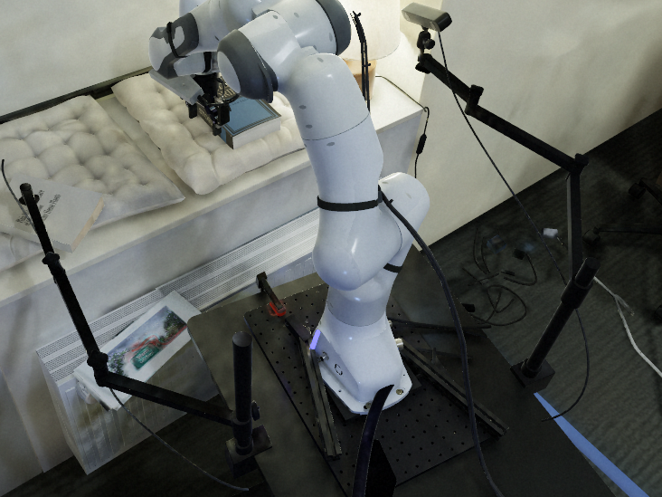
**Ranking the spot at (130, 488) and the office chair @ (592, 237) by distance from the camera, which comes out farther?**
When the spot at (130, 488) and the office chair @ (592, 237) are compared by camera distance, the farther is the office chair @ (592, 237).

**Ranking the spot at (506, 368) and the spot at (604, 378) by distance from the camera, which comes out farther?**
When the spot at (506, 368) and the spot at (604, 378) are compared by camera distance, the farther is the spot at (604, 378).

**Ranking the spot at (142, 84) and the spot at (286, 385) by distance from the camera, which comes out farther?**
When the spot at (142, 84) and the spot at (286, 385) are compared by camera distance, the farther is the spot at (142, 84).

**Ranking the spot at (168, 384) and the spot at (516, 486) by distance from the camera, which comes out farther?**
When the spot at (168, 384) and the spot at (516, 486) are compared by camera distance, the farther is the spot at (168, 384).

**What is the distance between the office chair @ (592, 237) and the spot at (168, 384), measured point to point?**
Between the office chair @ (592, 237) and the spot at (168, 384), the distance is 1.72 m.

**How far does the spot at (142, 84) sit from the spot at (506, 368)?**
Going straight from the spot at (506, 368) to the spot at (142, 84) covers 1.13 m.

